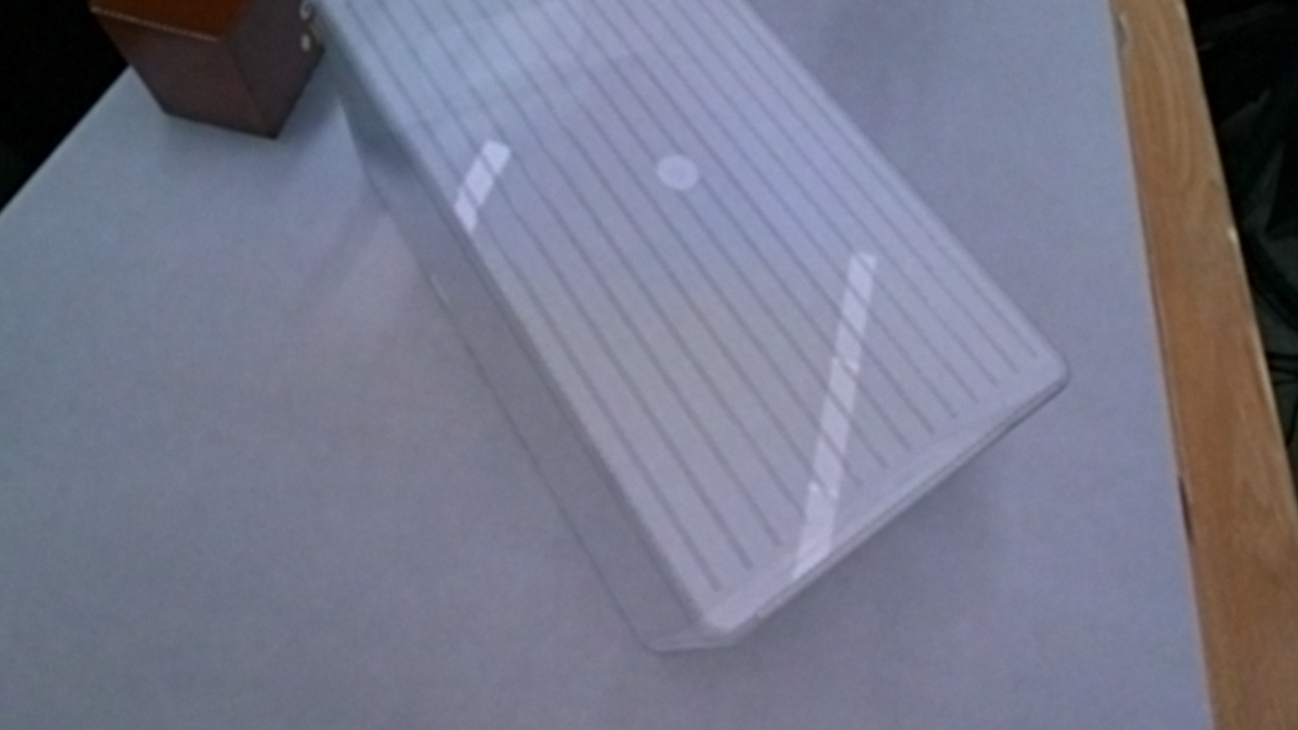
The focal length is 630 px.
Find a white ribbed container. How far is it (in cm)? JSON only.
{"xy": [792, 288], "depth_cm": 19.3}
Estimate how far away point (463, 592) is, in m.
0.213
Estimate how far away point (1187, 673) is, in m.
0.245
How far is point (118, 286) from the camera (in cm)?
23.5
